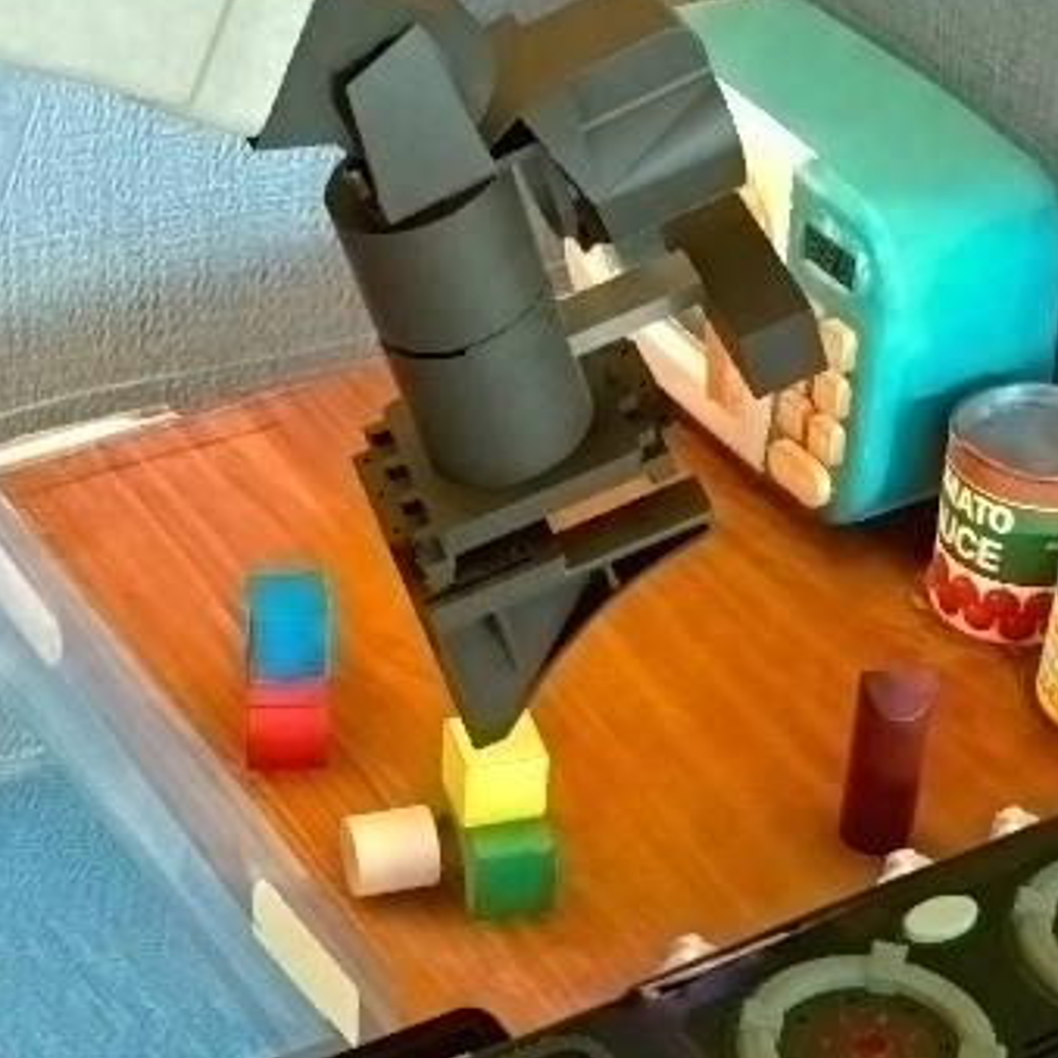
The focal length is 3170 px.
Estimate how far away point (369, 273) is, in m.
0.956
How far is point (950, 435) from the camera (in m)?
1.237
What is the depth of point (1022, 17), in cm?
125.5
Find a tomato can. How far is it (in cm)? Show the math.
Position in the image: (1043, 454)
Edge pixels: (993, 642), (1048, 384)
Apparent size = √((1048 - 993)² + (642 - 384)²) = 264 px
Actual size ≈ 10.5 cm
Depth = focal length × actual size / apparent size = 3170 × 10.5 / 264 = 126.1 cm
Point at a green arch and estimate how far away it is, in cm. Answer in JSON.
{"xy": [513, 884], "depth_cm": 112.0}
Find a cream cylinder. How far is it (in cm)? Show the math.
Position in the image: (410, 859)
Edge pixels: (343, 858), (439, 842)
Apparent size = √((439 - 343)² + (858 - 842)²) = 97 px
Actual size ≈ 3.5 cm
Depth = focal length × actual size / apparent size = 3170 × 3.5 / 97 = 114.4 cm
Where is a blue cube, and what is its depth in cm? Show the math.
Position in the image: (291, 653)
Edge pixels: (288, 571), (288, 680)
Apparent size = 680 - 571 = 109 px
Actual size ≈ 4.1 cm
Depth = focal length × actual size / apparent size = 3170 × 4.1 / 109 = 119.2 cm
